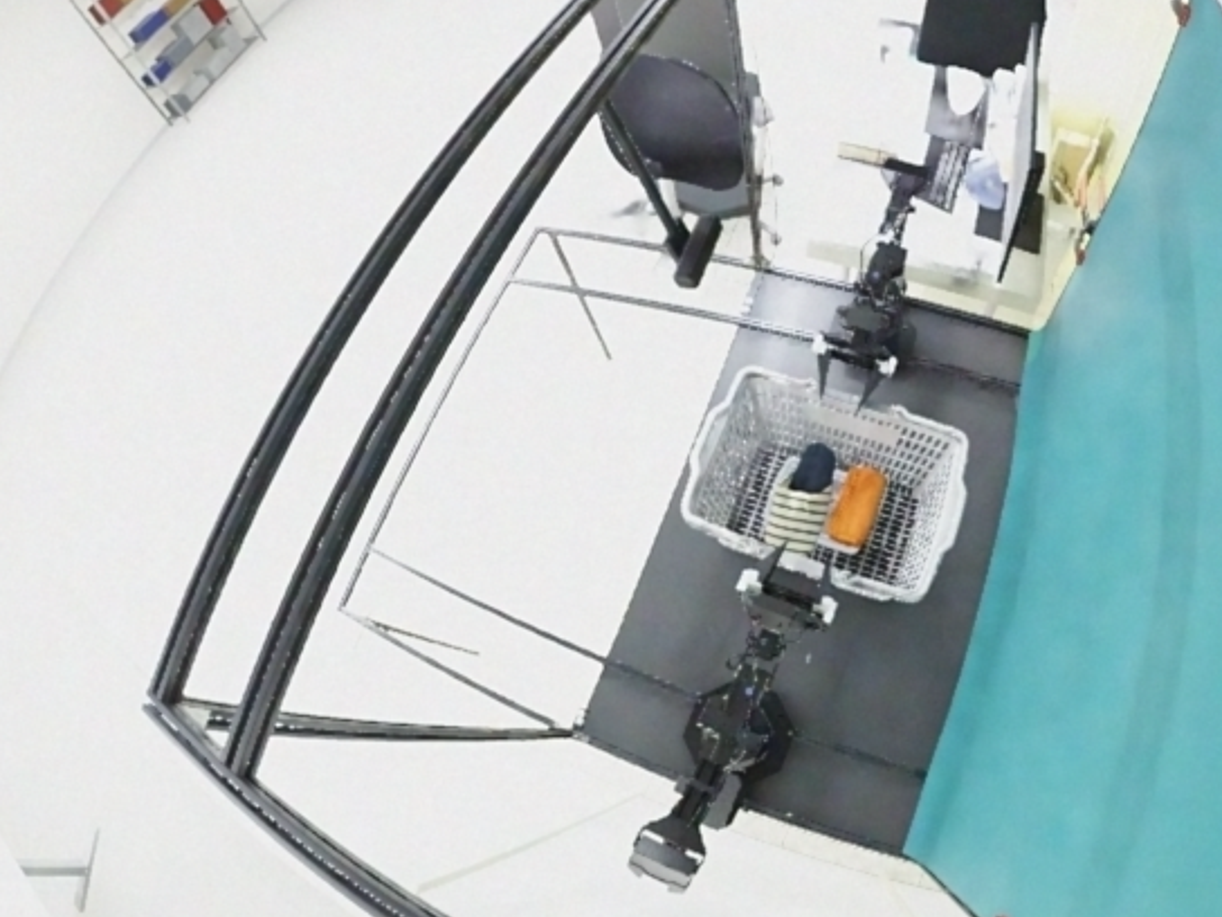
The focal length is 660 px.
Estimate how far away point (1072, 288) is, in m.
1.156
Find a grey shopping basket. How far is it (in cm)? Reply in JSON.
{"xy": [944, 533], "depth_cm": 104.3}
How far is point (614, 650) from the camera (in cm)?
130.8
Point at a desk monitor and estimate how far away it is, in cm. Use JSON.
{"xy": [1029, 171], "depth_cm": 111.2}
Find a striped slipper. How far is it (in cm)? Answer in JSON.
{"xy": [809, 486], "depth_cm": 127.8}
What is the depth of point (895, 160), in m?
1.189
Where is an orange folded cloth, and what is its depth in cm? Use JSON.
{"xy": [850, 520], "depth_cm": 121.6}
